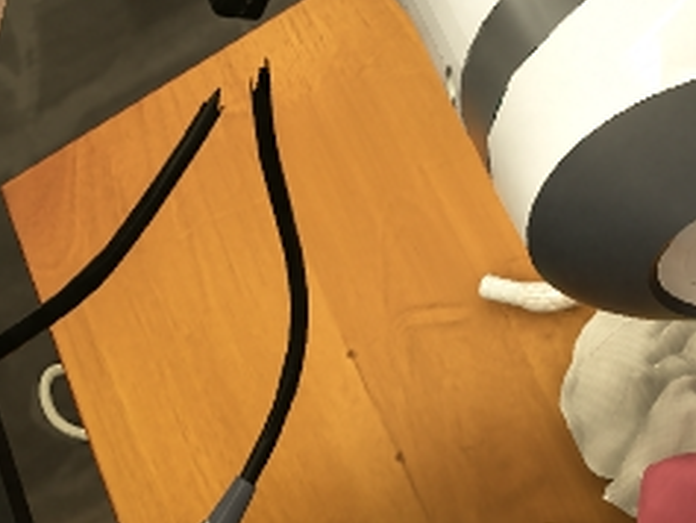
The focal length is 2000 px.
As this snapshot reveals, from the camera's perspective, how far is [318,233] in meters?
1.04

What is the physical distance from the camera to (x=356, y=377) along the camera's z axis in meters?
0.99

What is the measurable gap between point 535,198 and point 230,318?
1.918 feet

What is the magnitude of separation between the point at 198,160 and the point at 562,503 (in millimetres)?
307

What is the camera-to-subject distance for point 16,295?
228.8cm

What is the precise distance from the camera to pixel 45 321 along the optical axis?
480 millimetres

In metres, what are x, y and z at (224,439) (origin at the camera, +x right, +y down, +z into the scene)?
(-0.061, 0.089, 1.000)

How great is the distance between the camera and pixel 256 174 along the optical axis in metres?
1.07

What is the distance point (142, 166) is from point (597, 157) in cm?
68.4

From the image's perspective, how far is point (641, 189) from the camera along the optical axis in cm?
44.6

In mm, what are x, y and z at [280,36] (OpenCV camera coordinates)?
(-37, -123, 1113)

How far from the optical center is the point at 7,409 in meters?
2.21

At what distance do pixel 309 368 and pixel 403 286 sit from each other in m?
0.06

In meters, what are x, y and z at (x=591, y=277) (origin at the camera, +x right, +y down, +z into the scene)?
(0.057, 0.004, 0.470)

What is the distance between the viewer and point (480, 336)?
38.12 inches

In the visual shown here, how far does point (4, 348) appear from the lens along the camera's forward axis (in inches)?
18.60
